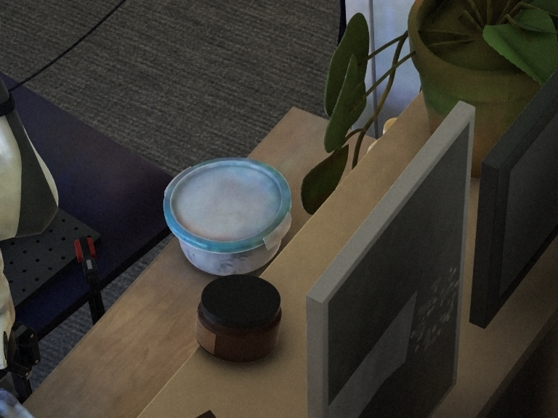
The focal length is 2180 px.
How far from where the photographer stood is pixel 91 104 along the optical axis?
14.175 ft

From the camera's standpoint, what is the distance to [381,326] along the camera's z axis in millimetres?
1598

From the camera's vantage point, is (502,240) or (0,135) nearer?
(502,240)

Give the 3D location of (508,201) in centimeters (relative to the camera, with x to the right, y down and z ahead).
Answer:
(18.7, -0.6, 177.0)

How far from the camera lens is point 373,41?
3.12 metres

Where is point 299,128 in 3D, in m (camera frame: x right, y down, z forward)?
(0.030, -0.116, 3.138)

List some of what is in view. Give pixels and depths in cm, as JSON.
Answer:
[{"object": "black jar lid", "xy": [248, 292], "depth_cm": 182.6}, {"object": "brown jar", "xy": [216, 337], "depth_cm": 182.7}]

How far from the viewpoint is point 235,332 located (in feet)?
5.95

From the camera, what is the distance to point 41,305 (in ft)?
9.75

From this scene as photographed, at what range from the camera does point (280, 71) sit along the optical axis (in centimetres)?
435.3

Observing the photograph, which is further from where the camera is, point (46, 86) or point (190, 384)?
point (46, 86)

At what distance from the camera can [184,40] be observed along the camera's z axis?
4436 mm

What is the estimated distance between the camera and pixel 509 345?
184.6 centimetres

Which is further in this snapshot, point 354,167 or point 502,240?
point 354,167

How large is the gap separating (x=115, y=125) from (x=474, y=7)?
2.40 meters

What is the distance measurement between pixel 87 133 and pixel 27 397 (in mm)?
612

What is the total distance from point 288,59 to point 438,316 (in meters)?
2.70

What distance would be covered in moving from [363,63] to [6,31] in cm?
263.2
